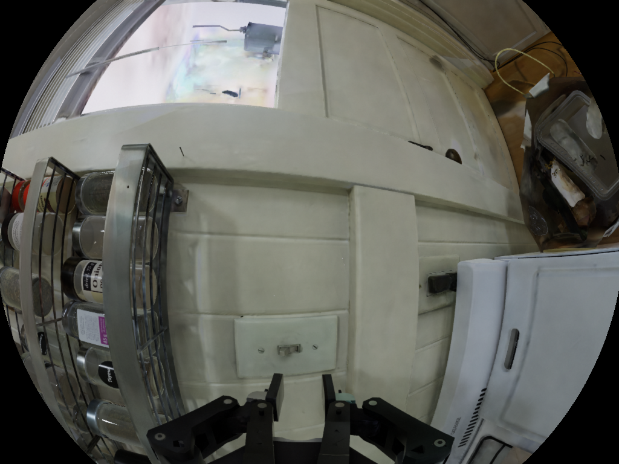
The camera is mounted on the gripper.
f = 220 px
> Which sits further from the lens, the spot at pixel (349,377) or the spot at pixel (296,26)?
It would be the spot at pixel (296,26).
> How far from the camera would you say the spot at pixel (410,87) is, in centimeters?
That's 53.4 centimetres.
> Could you estimate how far the spot at pixel (358,329) is from the camera, in centimeters?
Approximately 22.4 centimetres.
> Say the depth of the spot at pixel (226,197). Measure in centimeters.
21.8 centimetres or so.
> Quick one: depth of the spot at pixel (303,170), in centimeters?
Its depth is about 22.8 centimetres.
